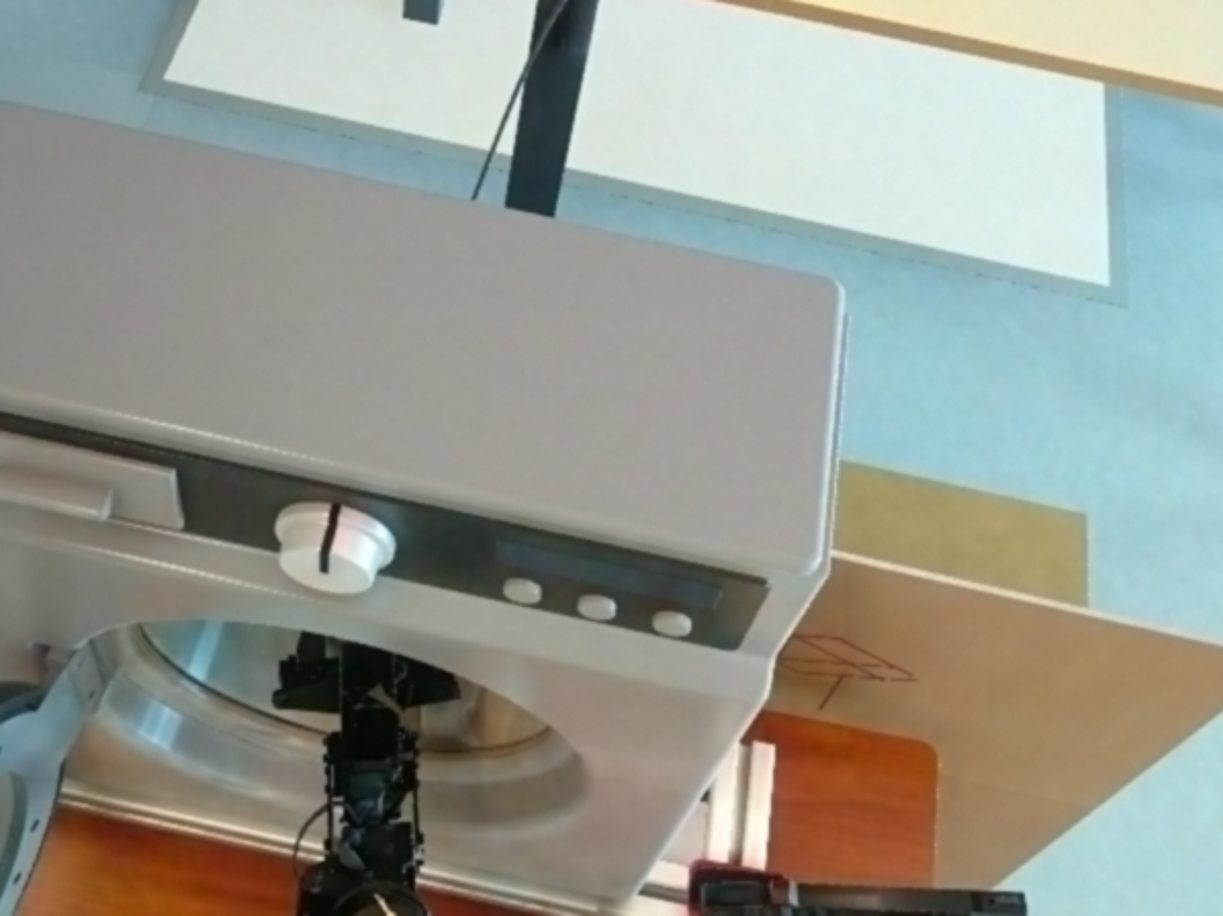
**Question:** When you look at this picture and think about how far things are from the camera, which would you say is nearer, the washing machine soap drawer or the grey washing machine door? Answer in JSON.
**Answer:** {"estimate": "washing machine soap drawer"}

**Question:** Please tell me the depth of the grey washing machine at (649, 393) as seen from the camera. (in cm) Roughly is fine. Answer in JSON.
**Answer:** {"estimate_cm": 64}

**Question:** How far should the jaws open to grab the washing machine dial (cm)? Roughly is fine. Answer in JSON.
**Answer:** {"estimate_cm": 5}

**Question:** Estimate depth: the washing machine dial. (in cm) Roughly is fine. Answer in JSON.
**Answer:** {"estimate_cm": 63}

